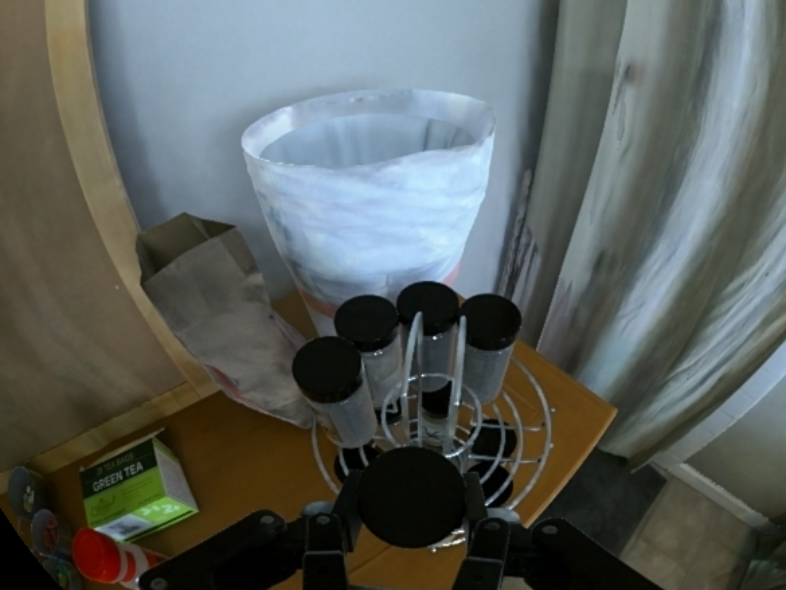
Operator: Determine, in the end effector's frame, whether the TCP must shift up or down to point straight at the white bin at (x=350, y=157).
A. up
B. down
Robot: A
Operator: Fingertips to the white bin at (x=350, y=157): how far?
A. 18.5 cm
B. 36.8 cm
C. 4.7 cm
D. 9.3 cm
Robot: B
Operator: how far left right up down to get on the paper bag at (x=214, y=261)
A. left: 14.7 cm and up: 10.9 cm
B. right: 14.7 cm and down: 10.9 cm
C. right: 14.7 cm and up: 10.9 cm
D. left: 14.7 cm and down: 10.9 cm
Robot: A
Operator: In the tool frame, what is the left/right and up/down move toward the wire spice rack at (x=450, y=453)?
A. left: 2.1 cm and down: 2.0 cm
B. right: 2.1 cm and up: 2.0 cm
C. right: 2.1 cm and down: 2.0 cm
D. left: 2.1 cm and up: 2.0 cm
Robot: C
